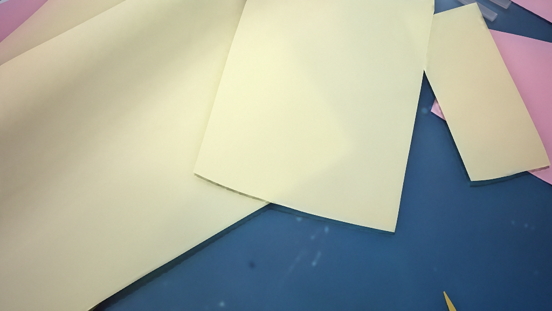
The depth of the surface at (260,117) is thirty-eight centimetres.
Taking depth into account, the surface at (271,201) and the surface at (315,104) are eight centimetres apart.
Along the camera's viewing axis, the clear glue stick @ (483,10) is forty-two centimetres out.
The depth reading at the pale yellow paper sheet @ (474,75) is forty centimetres.
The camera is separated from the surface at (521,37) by forty-one centimetres.
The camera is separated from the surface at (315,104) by thirty-nine centimetres.
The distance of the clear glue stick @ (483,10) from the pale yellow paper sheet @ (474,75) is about six centimetres.
